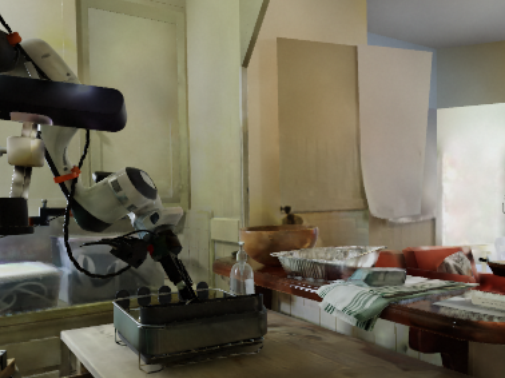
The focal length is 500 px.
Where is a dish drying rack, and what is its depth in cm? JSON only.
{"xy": [160, 343], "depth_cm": 109.2}
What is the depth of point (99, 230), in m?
1.123
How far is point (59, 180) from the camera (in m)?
1.074
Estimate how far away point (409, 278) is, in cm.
136.8
